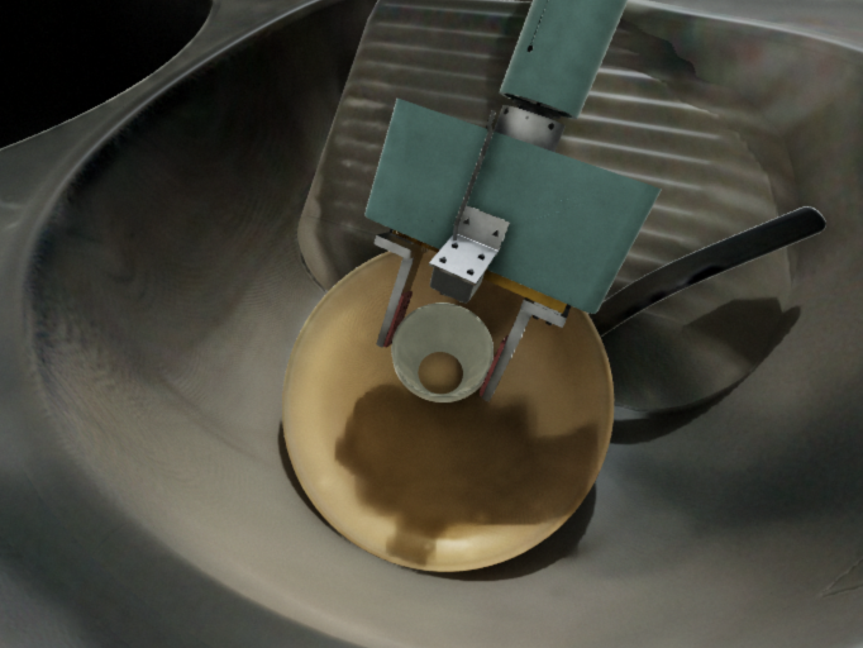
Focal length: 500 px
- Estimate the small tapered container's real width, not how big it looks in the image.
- around 6.8 centimeters
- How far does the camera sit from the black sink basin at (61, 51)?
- around 69.3 centimeters
